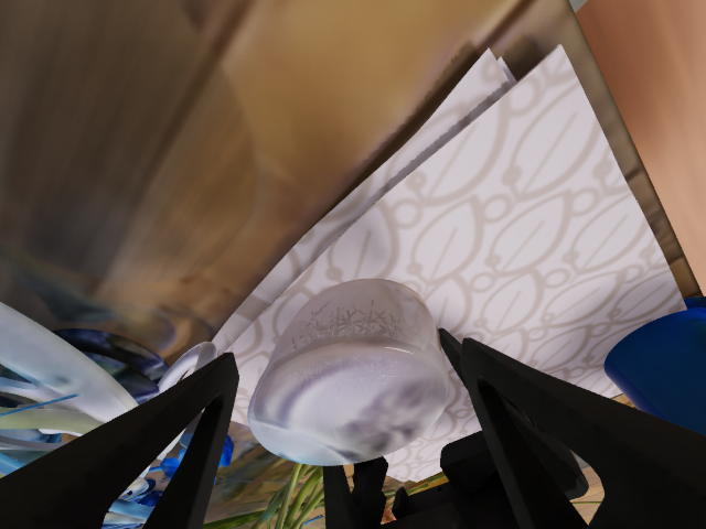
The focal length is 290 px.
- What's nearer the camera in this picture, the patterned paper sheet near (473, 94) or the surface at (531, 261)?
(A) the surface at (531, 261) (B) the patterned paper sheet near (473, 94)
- B
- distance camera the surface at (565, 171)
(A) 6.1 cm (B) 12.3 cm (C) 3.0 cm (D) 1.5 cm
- B
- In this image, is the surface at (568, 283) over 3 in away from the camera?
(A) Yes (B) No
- A
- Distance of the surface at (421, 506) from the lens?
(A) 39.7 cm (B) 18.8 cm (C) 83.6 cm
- B
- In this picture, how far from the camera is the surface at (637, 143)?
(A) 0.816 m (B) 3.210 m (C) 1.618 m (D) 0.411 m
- A
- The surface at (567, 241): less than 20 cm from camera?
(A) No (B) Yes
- B
